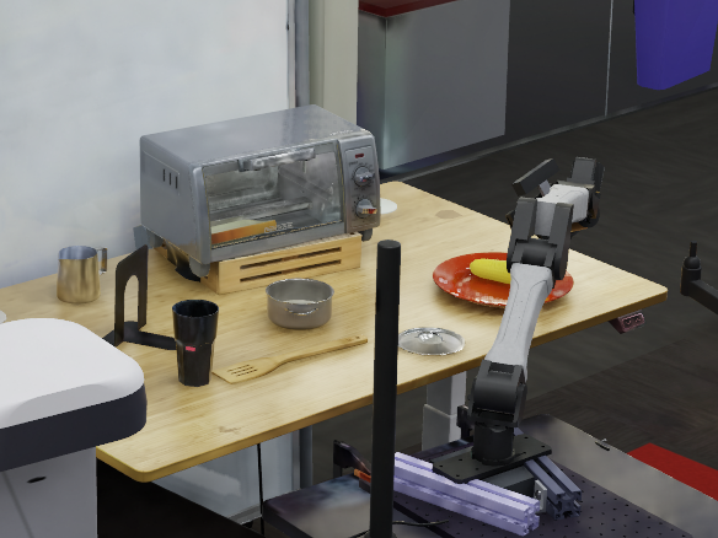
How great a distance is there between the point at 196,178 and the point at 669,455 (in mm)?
1859

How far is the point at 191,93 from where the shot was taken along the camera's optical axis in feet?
14.95

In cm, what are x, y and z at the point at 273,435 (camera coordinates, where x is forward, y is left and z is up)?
(380.2, 13.6, -26.5)

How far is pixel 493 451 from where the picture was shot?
12.297 feet

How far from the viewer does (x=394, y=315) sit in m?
3.46

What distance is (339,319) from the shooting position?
13.821 feet

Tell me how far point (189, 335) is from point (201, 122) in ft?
2.65

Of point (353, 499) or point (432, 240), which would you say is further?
point (432, 240)

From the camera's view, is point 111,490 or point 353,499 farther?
point 111,490

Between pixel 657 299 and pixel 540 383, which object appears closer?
pixel 657 299

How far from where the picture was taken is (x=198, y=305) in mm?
3942

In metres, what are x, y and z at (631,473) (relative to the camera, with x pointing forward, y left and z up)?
(3.891, -0.443, -0.333)

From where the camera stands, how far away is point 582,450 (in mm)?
3970

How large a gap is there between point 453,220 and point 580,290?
412 millimetres

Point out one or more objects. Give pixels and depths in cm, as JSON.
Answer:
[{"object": "metal milk jug", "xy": [74, 279], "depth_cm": 422.5}, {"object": "black cup", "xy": [191, 342], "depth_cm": 388.9}, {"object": "silver pot lid", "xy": [451, 344], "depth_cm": 411.4}, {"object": "grey toaster oven", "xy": [306, 160], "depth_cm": 428.6}, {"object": "black metal bookend", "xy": [129, 332], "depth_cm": 412.8}]

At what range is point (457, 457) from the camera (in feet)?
12.40

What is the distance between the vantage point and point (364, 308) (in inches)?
167.84

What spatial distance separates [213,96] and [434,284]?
0.59 metres
